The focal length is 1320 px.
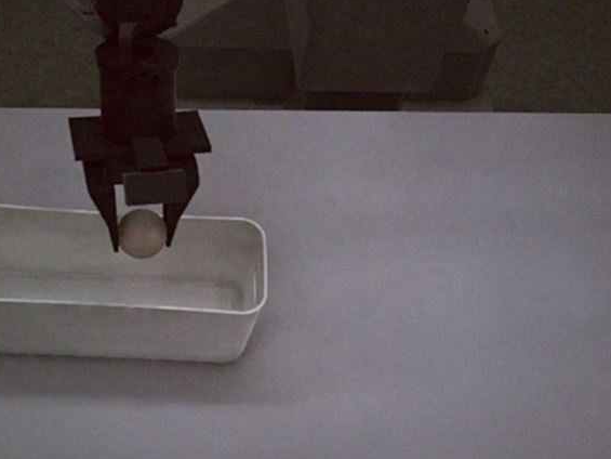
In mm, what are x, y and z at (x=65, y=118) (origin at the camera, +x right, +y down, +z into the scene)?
(-234, -108, 1280)

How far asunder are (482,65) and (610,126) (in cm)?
45.6

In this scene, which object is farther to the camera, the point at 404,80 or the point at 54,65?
the point at 54,65

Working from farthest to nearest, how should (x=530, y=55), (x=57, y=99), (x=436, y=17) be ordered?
(x=530, y=55), (x=57, y=99), (x=436, y=17)

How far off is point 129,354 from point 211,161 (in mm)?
235

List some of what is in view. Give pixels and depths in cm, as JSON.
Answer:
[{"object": "ball", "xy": [143, 233], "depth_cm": 102.8}]

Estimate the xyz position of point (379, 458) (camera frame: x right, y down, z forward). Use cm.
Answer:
(6.2, 19.4, 111.8)

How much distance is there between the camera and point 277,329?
3.861ft

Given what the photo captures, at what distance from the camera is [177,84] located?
5.814ft

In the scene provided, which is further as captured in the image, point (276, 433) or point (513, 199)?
point (513, 199)

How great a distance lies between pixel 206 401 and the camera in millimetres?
1124

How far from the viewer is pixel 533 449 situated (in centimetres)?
114.6

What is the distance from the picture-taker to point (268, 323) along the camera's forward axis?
1179 millimetres

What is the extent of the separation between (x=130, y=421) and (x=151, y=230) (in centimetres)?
17.8

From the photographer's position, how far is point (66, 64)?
213.2cm

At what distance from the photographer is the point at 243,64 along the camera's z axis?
1754mm

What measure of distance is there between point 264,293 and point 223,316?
3.9 cm

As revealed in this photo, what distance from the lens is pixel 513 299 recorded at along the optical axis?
1.24m
